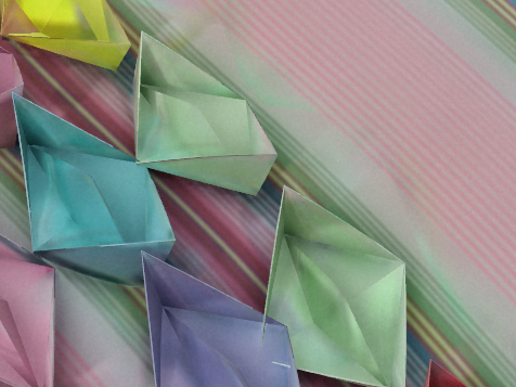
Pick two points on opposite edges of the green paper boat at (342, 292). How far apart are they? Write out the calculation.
Actual size ≈ 4.4 cm
Edges: (330, 377), (352, 226)
Size in the image = √((352 - 330)² + (377 - 226)²) = 153 px
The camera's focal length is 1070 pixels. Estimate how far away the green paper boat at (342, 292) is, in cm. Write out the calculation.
Depth = focal length · actual size / size in the image = 1070 · 4.4 / 153 = 30.8 cm
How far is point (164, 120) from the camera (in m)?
0.34
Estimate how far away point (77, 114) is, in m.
0.34
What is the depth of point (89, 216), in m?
0.32
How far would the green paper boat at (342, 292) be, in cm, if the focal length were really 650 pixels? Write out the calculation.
Depth = focal length · actual size / size in the image = 650 · 4.4 / 153 = 18.7 cm
